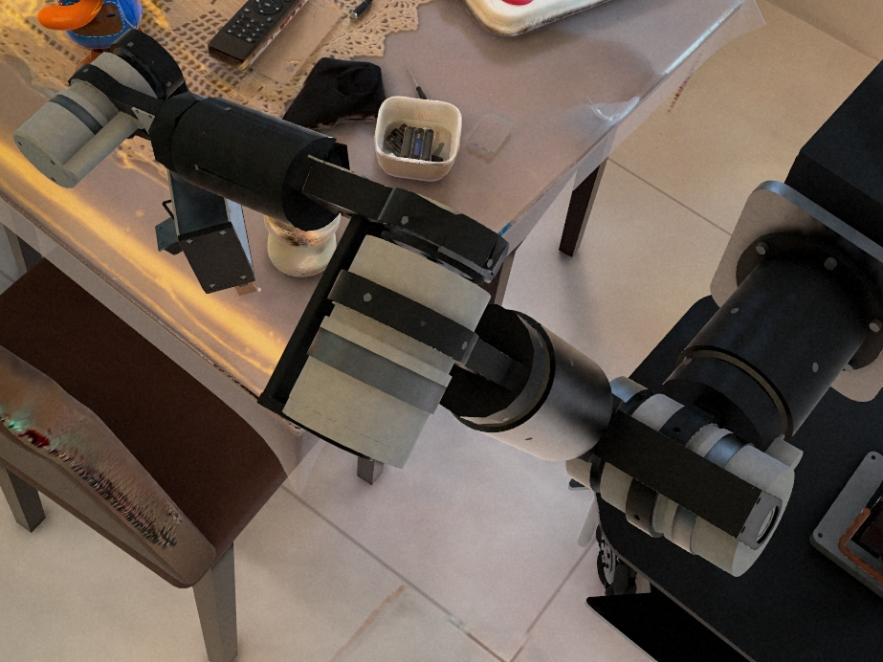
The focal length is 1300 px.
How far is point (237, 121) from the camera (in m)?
0.85
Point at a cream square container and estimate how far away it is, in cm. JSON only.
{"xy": [425, 111], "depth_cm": 137.8}
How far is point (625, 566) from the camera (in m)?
1.83
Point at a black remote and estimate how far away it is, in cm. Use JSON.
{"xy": [242, 33], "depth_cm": 139.5}
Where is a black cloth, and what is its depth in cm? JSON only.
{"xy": [359, 84], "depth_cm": 139.6}
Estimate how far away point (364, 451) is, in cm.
71.4
